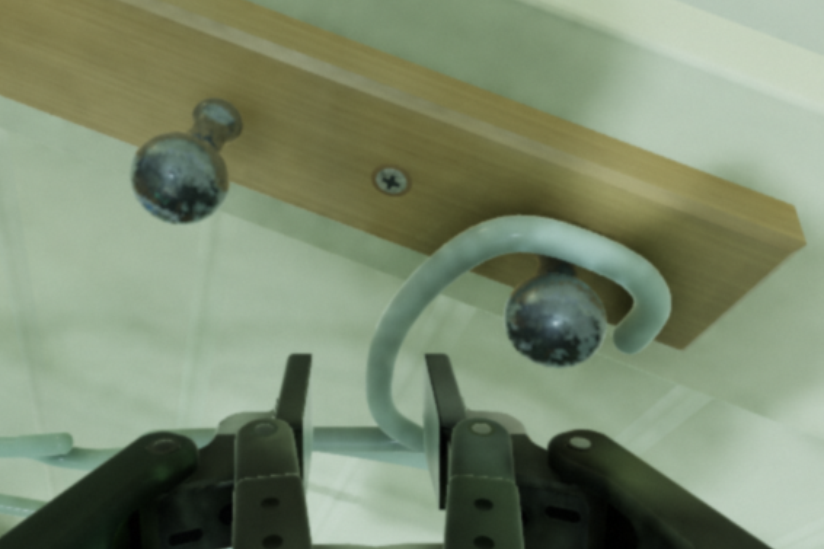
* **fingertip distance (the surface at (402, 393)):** 0.090m
